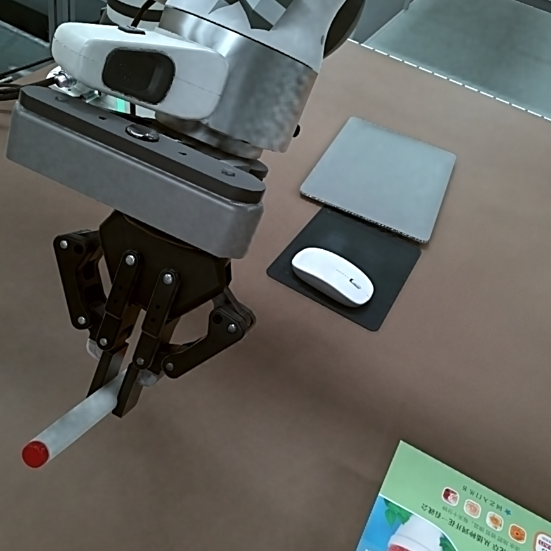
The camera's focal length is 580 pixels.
Please determine whether the grey laptop near [356, 181] is closer to the camera than the white computer mouse near [339, 282]. (yes/no)
No.

Check if the spot at [449, 438] is closer to camera than the spot at [386, 58]. (yes/no)
Yes.

Can you tell me whether the spot at [88, 78] or the spot at [386, 421] is closer to the camera?
The spot at [88, 78].

How far into the scene is the spot at [266, 123], counting from the camera?
0.292m.

Please estimate how far the white computer mouse near [339, 282] lies from the spot at [449, 438].
0.226m.

Checking: how far is the spot at [183, 359] from my camera right now?
0.345m.

